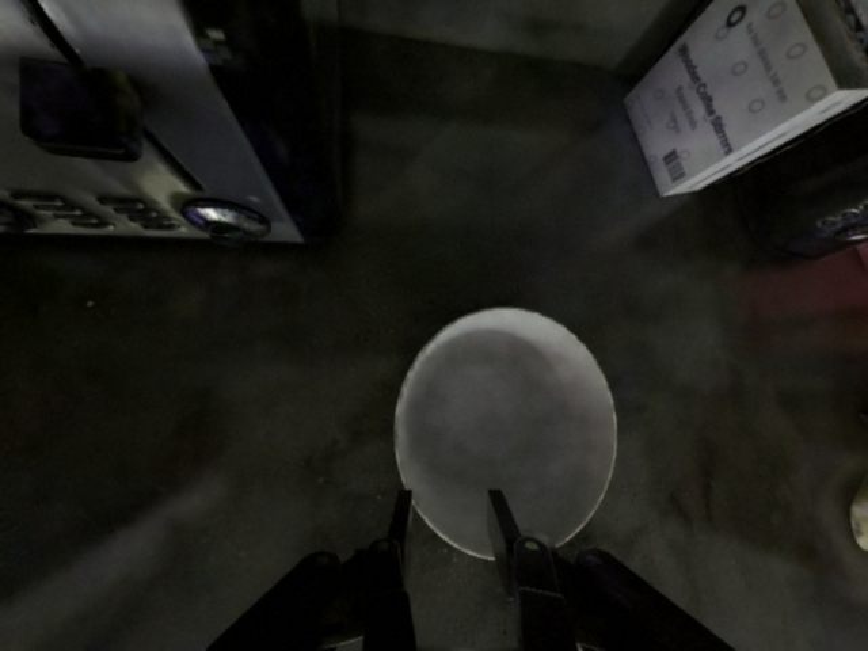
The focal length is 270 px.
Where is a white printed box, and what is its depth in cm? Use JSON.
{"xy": [715, 76], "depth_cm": 28.0}
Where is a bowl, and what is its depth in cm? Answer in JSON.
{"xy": [517, 427], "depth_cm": 26.0}
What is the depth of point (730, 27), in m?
0.262
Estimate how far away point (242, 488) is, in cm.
20.9
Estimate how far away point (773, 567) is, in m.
0.299
